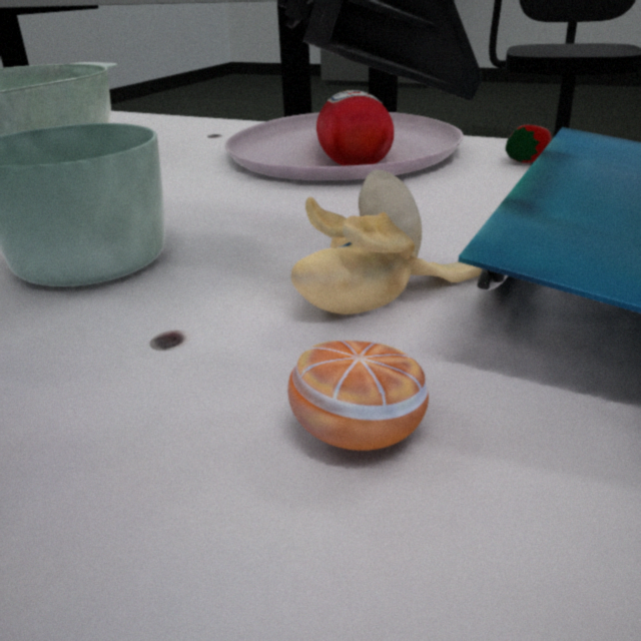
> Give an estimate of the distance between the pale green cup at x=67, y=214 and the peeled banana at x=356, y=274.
7.4 inches
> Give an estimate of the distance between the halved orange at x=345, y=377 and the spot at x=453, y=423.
2.6 inches
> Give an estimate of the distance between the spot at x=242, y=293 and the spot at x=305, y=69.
65.5 inches
